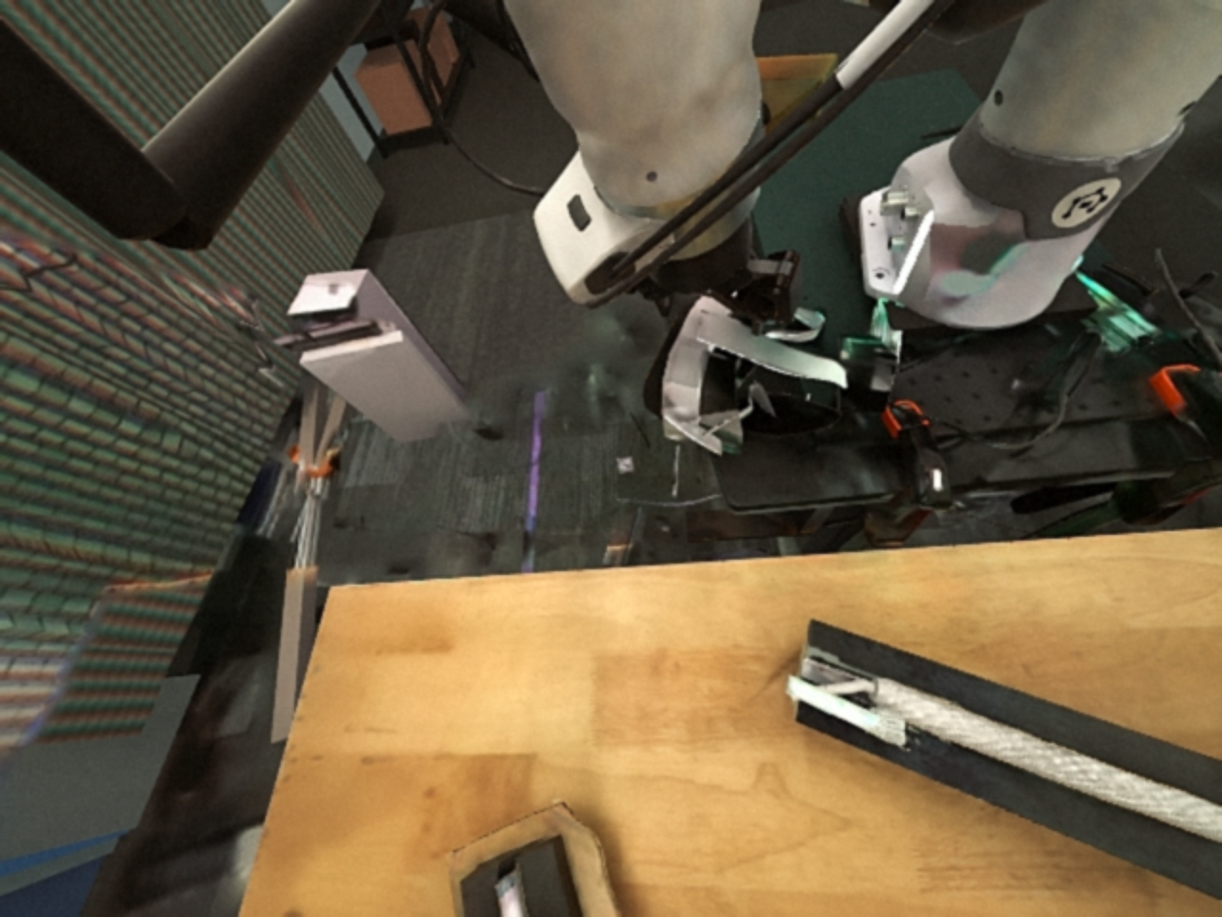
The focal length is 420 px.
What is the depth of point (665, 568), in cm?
39.6
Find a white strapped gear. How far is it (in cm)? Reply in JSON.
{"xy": [718, 362], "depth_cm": 38.7}
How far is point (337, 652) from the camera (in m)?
0.416
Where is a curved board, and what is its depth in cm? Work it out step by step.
Location: (543, 856)
Opposite edges: (446, 859), (605, 859)
Size in the image = 605 - 446 = 159 px
Physical size ≈ 10.8 cm
Distance = focal length · physical size / size in the image = 420 · 10.8 / 159 = 28.5 cm
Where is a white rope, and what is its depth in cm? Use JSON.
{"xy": [1053, 757], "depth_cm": 23.6}
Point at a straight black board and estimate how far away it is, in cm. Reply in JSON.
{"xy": [1119, 822], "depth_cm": 23.0}
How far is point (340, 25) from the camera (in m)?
0.225
